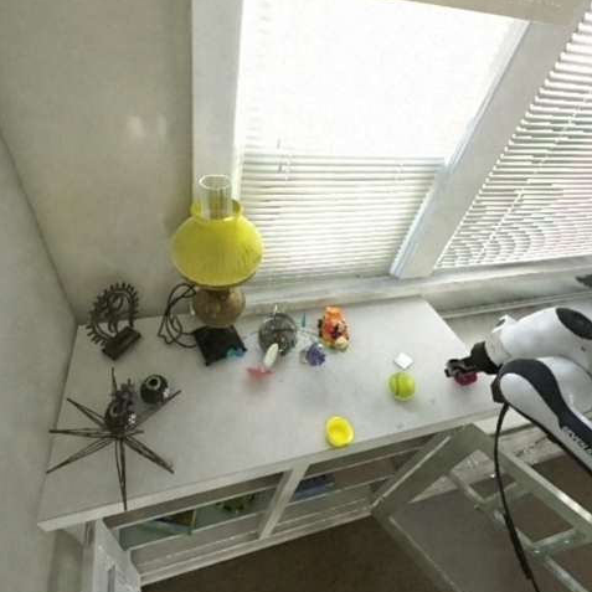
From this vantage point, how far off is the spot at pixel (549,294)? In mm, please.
1753 millimetres
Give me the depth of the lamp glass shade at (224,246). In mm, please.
610 millimetres
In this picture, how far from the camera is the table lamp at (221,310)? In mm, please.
765 millimetres
